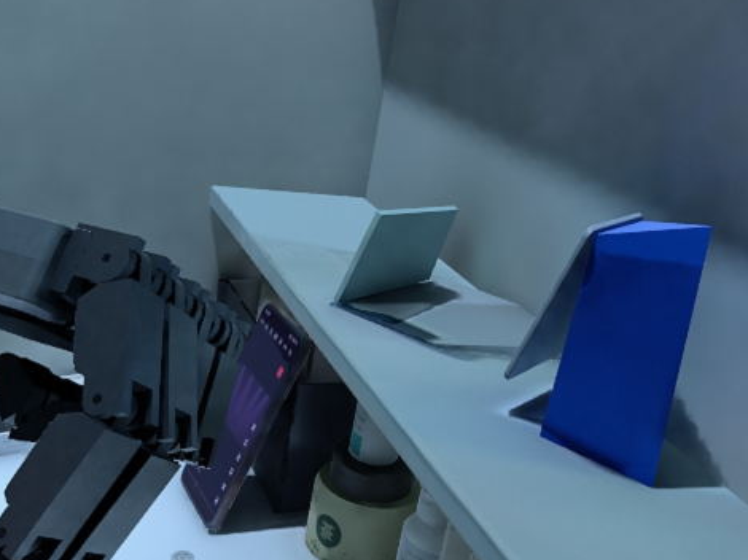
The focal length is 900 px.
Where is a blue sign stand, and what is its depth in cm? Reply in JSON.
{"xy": [623, 290], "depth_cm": 43.0}
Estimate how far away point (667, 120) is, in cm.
49.8
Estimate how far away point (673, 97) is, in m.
0.493
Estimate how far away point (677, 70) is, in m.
0.492
